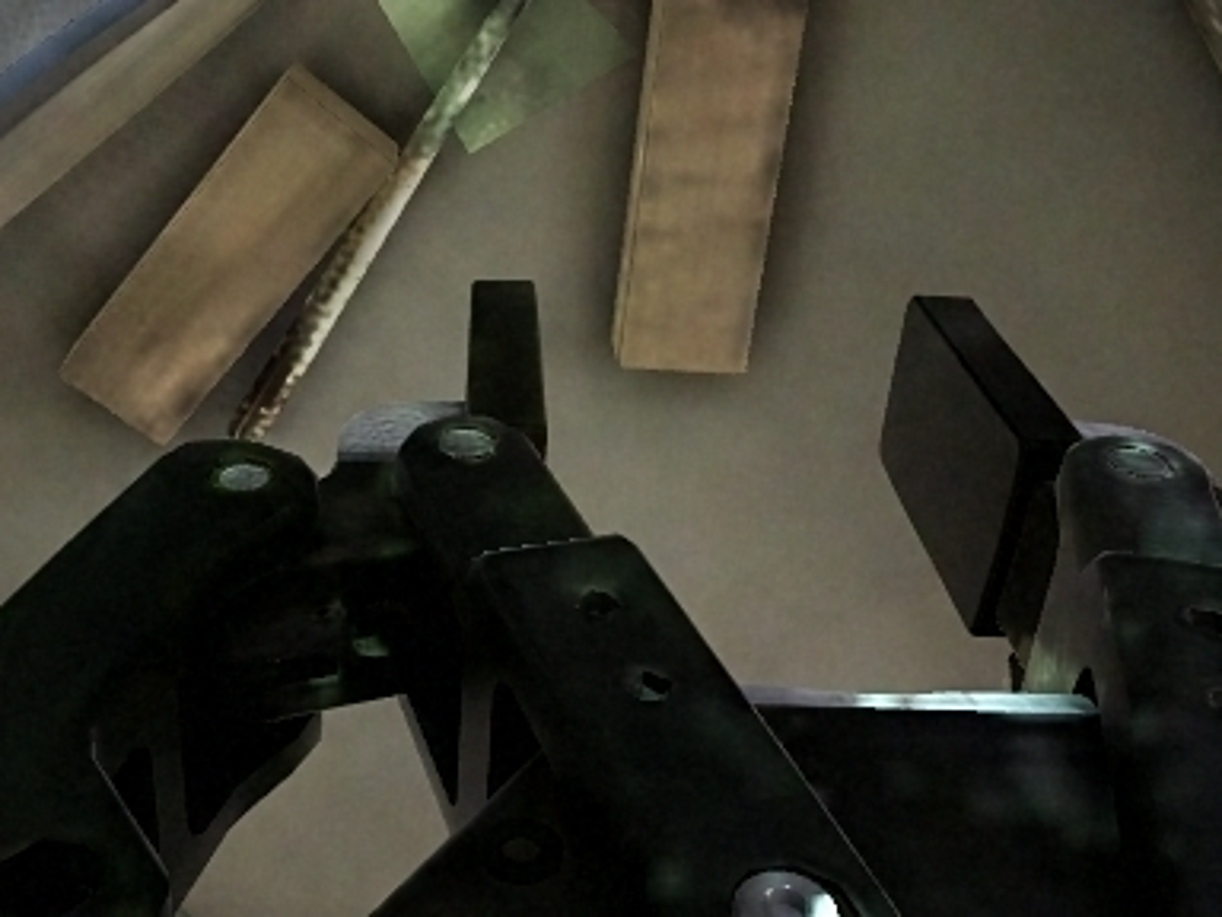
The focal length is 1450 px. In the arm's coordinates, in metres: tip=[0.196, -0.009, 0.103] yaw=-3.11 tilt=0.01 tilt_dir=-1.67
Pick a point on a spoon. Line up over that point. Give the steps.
Spoon: pixel (275, 380)
Spot straight below the gripper: (608, 97)
Gap right in the image ≈ -0.064 m
Gap up in the image ≈ -0.059 m
Image right, in the arm's axes = (cos(yaw), sin(yaw)) = (cos(-3.11), sin(-3.11)) = (-1.000, -0.032)
Image up, in the arm's axes = (-sin(yaw), cos(yaw)) = (0.032, -1.000)
Move = gap right · image right + gap up · image up = -0.064 · (-1.000, -0.032) + (-0.059) · (0.032, -1.000) = (0.062, 0.061) m
Goal = tip + move = (0.196, -0.009) + (0.062, 0.061) = (0.258, 0.052) m
Length of the move = √(0.062² + 0.061²) = 0.087 m
Lined up before moving (within 0.02 m)? 0.087 ≥ 0.02, so no
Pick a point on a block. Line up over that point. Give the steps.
Block: pixel (246, 211)
Spot straight below the gripper: (608, 97)
Gap right in the image ≈ -0.067 m
Gap up in the image ≈ -0.019 m
Image right, in the arm's axes = (cos(yaw), sin(yaw)) = (cos(-3.11), sin(-3.11)) = (-1.000, -0.032)
Image up, in the arm's axes = (-sin(yaw), cos(yaw)) = (0.032, -1.000)
Move = gap right · image right + gap up · image up = -0.067 · (-1.000, -0.032) + (-0.019) · (0.032, -1.000) = (0.066, 0.021) m
Goal = tip + move = (0.196, -0.009) + (0.066, 0.021) = (0.262, 0.012) m
Length of the move = √(0.066² + 0.021²) = 0.069 m
Lined up before moving (within 0.02 m)? 0.069 ≥ 0.02, so no
